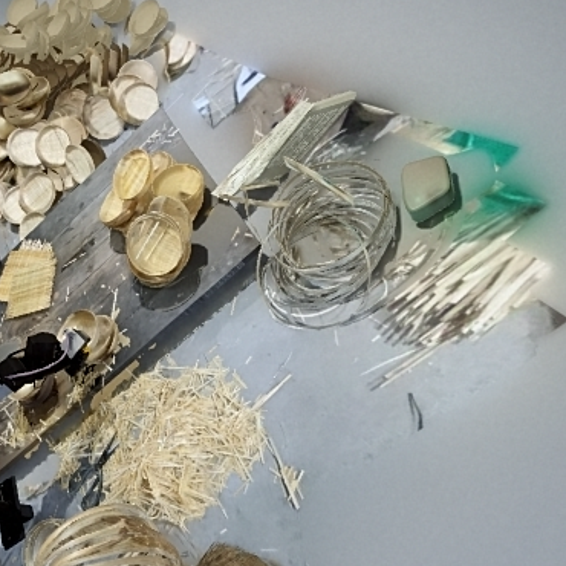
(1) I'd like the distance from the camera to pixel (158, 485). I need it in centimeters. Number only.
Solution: 157
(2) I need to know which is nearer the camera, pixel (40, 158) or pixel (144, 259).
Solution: pixel (144, 259)
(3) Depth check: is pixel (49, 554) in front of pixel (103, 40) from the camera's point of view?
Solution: Yes.
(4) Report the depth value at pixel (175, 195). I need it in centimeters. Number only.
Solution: 183
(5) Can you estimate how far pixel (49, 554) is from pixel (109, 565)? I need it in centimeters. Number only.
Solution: 16
